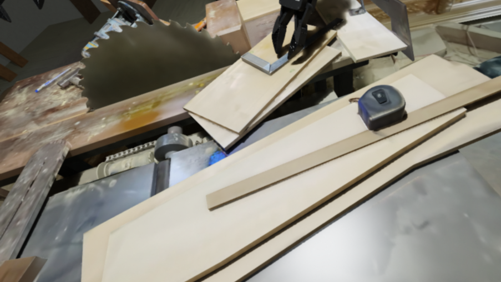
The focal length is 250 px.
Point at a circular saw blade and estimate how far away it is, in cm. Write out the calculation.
Position in the image: (199, 53)
Endpoints: (82, 75), (209, 33)
Span in the image = sqrt((209 - 82)^2 + (75 - 33)^2) = 134 px
True span ≈ 38.1 cm
Distance from the camera = focal length * true span / span in the image = 250 * 38.1 / 134 = 71.1 cm
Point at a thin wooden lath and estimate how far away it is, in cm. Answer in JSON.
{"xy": [287, 171], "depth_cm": 47.2}
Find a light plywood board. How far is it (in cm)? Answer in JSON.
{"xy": [327, 54], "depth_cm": 71.2}
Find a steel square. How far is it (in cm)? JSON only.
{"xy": [245, 57], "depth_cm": 73.7}
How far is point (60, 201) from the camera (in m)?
0.603
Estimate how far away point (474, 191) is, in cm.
42.7
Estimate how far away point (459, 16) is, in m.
1.907
